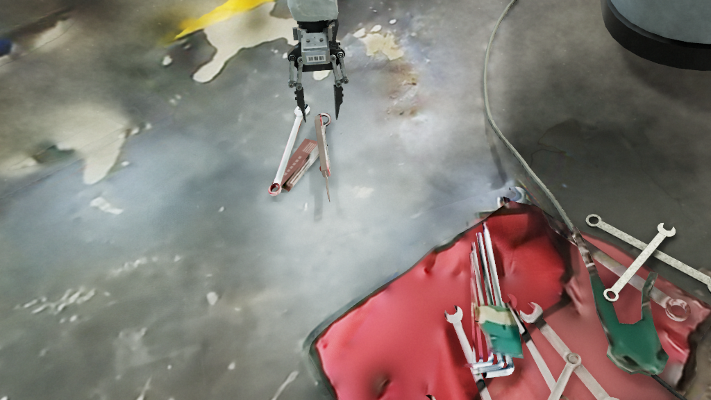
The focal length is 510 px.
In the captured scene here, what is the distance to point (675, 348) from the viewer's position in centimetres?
59.9

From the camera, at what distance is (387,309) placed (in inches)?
28.58

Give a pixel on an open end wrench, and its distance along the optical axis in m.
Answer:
(558, 347), 0.630 m

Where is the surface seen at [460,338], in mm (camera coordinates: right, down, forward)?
(138, 181, 671)

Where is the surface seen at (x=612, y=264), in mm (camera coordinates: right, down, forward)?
(335, 85, 667)

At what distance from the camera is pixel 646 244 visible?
0.675 m

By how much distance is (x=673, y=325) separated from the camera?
0.613 metres

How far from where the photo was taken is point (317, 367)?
2.317 ft

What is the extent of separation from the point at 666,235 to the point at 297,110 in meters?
0.661

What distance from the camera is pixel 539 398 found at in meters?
0.609

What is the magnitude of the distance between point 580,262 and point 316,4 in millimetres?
524

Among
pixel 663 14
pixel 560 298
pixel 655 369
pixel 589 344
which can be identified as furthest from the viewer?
pixel 663 14

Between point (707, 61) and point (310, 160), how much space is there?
629 millimetres

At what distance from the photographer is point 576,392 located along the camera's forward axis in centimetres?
60.2

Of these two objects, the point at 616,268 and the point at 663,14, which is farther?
the point at 663,14

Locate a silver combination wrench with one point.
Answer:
(659, 255)

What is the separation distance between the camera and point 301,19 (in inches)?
30.89

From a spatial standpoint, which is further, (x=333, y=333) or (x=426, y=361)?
(x=333, y=333)

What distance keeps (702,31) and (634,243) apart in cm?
30.9

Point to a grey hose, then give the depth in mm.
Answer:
[485,91], 900 mm
